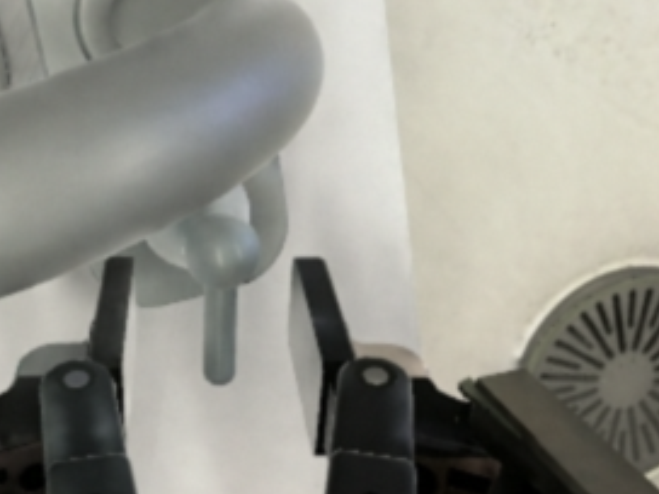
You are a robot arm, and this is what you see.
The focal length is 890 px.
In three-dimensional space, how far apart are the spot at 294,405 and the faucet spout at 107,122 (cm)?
21 cm
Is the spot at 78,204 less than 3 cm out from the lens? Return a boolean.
false
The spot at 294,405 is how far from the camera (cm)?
28 cm
